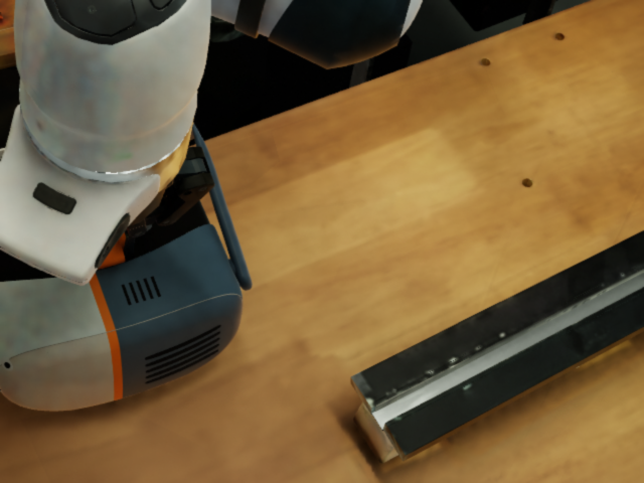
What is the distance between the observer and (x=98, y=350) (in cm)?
82.2

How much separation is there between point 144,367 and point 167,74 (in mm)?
347

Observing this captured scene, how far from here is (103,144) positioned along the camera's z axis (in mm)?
602

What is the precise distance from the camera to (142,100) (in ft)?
1.83

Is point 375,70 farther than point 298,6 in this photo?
Yes

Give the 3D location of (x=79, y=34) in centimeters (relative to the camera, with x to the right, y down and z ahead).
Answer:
(-9.9, -8.4, 52.1)

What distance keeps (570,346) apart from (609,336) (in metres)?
0.03

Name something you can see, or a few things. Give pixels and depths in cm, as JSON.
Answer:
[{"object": "long black beam", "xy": [489, 352], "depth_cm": 92.3}]

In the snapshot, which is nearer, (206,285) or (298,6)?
(298,6)

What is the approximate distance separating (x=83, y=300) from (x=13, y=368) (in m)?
0.06

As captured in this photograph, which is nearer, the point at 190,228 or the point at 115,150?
the point at 115,150

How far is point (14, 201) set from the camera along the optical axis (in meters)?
0.63

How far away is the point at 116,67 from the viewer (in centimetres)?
53.2

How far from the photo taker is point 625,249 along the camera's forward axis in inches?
38.42

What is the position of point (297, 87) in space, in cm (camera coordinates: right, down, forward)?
(-3.2, -19.9, 164.9)

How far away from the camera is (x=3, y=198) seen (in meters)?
0.63

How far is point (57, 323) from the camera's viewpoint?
819 millimetres

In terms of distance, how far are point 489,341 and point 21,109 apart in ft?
1.37
